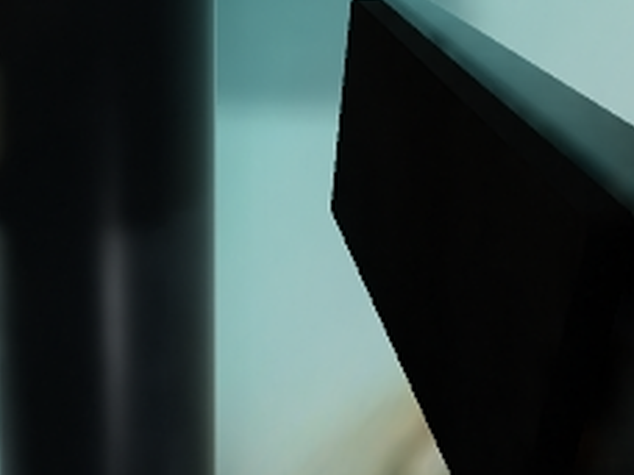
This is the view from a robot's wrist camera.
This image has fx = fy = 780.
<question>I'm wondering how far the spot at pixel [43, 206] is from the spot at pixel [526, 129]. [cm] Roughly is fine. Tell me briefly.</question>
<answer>Straight line: 6 centimeters.</answer>
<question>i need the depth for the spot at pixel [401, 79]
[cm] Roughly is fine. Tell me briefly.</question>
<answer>The camera is 7 centimeters from the spot at pixel [401, 79].</answer>
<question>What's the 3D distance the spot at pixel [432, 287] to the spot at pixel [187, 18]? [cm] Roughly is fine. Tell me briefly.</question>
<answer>approx 5 centimeters</answer>
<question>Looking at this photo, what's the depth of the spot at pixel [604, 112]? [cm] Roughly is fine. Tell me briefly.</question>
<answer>Approximately 6 centimeters.</answer>
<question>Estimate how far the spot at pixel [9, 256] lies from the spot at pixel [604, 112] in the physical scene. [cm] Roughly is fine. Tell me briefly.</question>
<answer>About 7 centimeters apart.</answer>
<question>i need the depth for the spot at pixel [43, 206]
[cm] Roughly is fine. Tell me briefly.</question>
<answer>About 10 centimeters from the camera.</answer>
